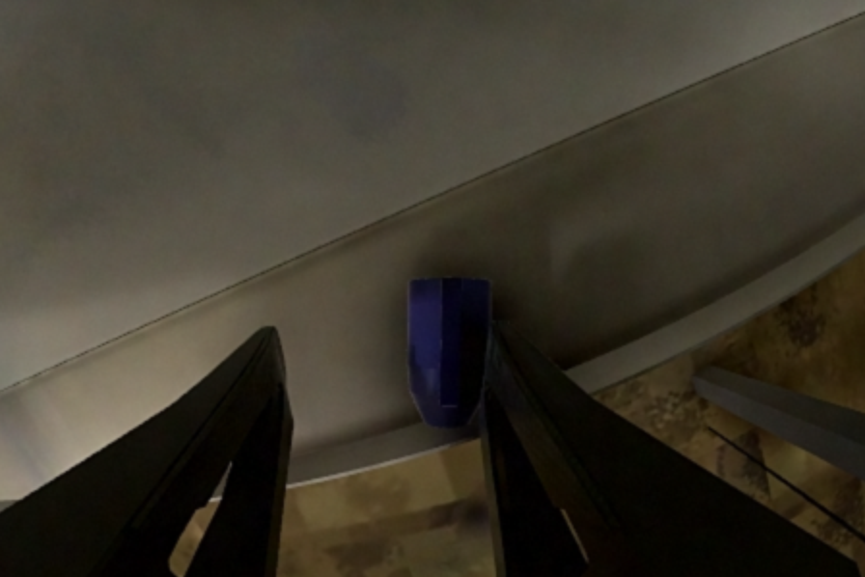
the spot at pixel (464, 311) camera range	10.0 centimetres.
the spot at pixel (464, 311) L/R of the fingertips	Right.
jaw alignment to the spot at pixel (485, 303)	Right: 2.3 centimetres, up: 0.5 centimetres.
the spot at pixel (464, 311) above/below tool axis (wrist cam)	Up: 0.6 centimetres.
